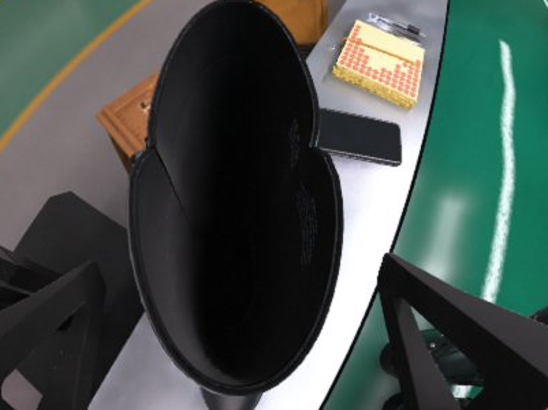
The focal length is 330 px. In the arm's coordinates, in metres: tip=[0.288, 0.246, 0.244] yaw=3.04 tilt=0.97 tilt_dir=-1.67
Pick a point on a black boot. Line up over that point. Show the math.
Black boot: at (254, 118)
Where the gripper would land: (246, 319)
Gap right in the image ≈ 0.009 m
Gap up in the image ≈ 0.097 m
Image right, in the arm's axes = (cos(yaw), sin(yaw)) = (cos(3.04), sin(3.04)) = (-0.995, 0.101)
Image up, in the arm's axes = (-sin(yaw), cos(yaw)) = (-0.101, -0.995)
Move = gap right × image right + gap up × image up = 0.009 × (-0.995, 0.101) + 0.097 × (-0.101, -0.995) = (-0.019, -0.096) m
New position = tip + move = (0.288, 0.246) + (-0.019, -0.096) = (0.269, 0.150) m
Length of the move = √((-0.019)² + (-0.096)²) = 0.098 m
Lined up already (within 0.02 m)? 0.098 ≥ 0.02, so no
